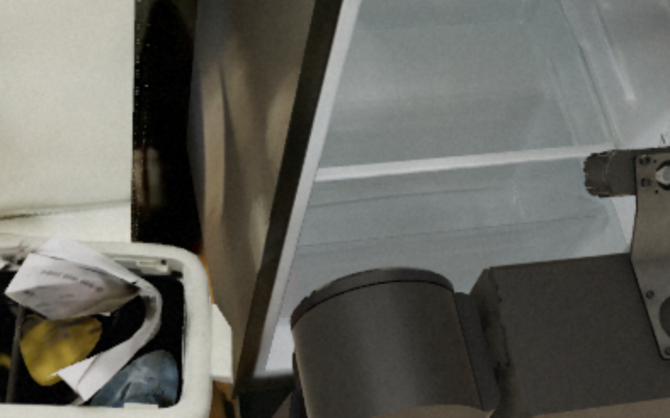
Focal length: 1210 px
In this picture, how far from the camera is point <461, 296>?
A: 1.8 metres B: 0.8 metres
Answer: B
which is nearer, point <189, 294> or point <456, 410>
A: point <456, 410> B: point <189, 294>
Answer: A
Does point <577, 286> appear deeper in the image than point <249, 158>?
A: No B: Yes
Answer: A
Kindly provide the distance between the white packaging at <84, 291> and point <461, 296>.
A: 0.7 metres B: 1.2 metres
Answer: A
